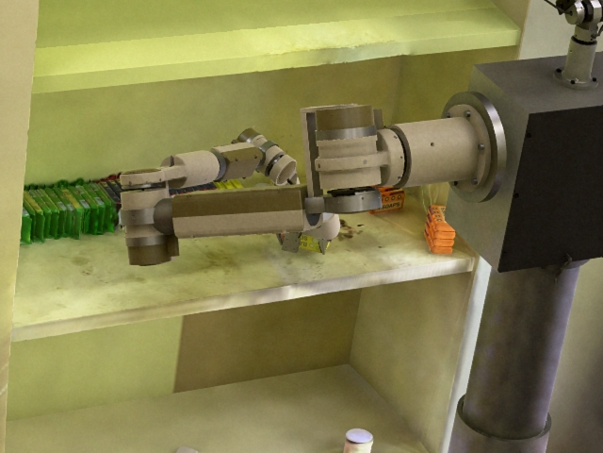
Prompt: How much distance separates the camera from the spot at pixel 440,175, in meters? Format: JSON
Response: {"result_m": 3.29}

Prompt: Give the depth of the spot at pixel 584,209 relative to the camera. Use meters. Format: JSON
Response: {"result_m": 3.40}

Prompt: the depth at the orange soap pack at 435,231, in meters? Format: JSON
Response: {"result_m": 4.05}

Prompt: From this vantage point, how far off is the dark soap pack at 118,206, in meters? Format: JSON
Response: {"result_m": 3.97}

Prompt: Depth reading at the spot at pixel 481,334, in meters? Format: JSON
Response: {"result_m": 3.57}

Prompt: What depth would a depth sensor at the camera report for the spot at pixel 543,371, in meters? Format: JSON
Response: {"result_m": 3.56}

